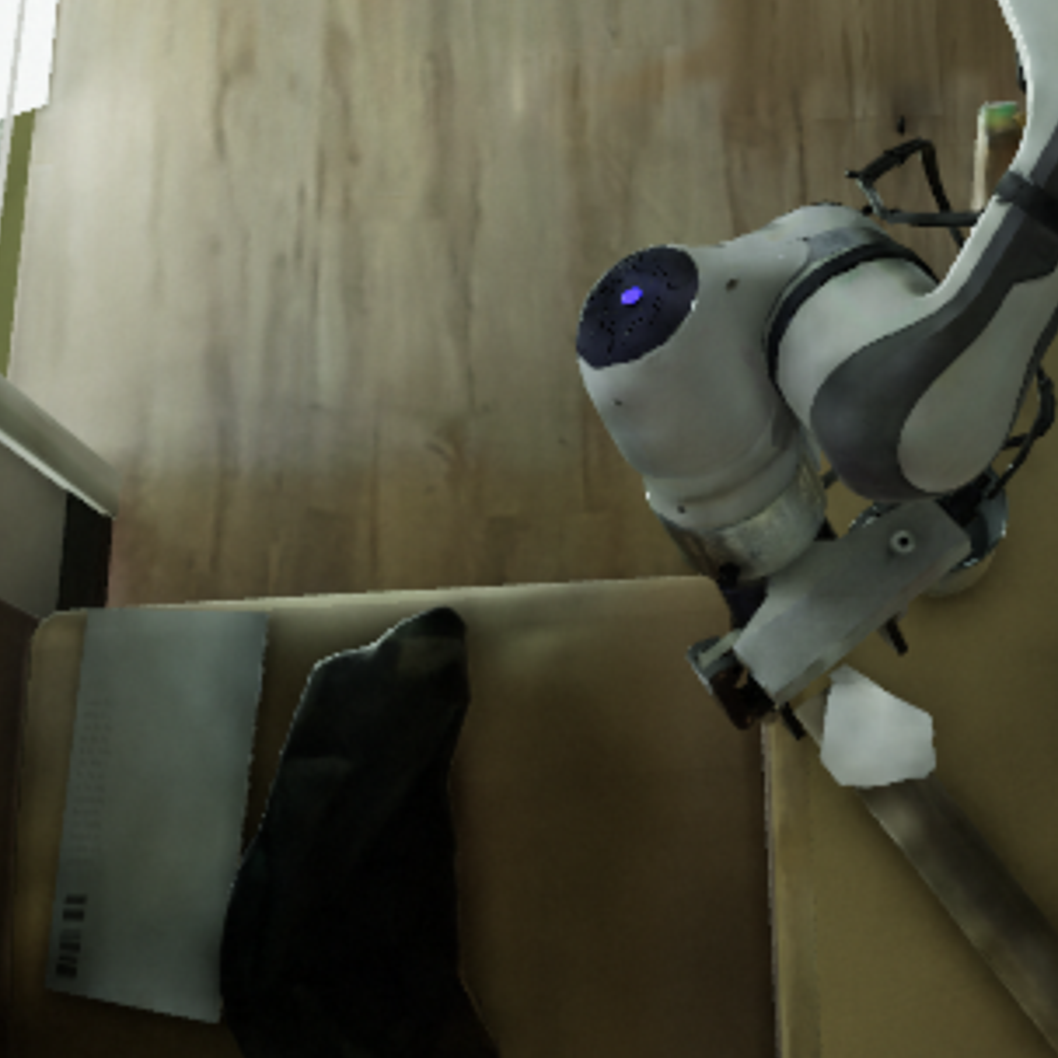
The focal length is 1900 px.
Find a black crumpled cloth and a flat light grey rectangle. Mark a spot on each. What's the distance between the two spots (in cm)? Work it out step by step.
Black crumpled cloth: pixel (333, 1010), depth ≈ 144.7 cm
Flat light grey rectangle: pixel (176, 707), depth ≈ 156.6 cm
Offset in the image plane ≈ 26.7 cm
Depth offset = 156.6 - 144.7 = 11.9 cm
Straight-line distance = √(offset in the image plane² + depth offset²) = √(26.7² + 11.9²) = 29.2 cm
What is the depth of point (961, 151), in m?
2.26
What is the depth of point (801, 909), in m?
1.23
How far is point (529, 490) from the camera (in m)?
2.13
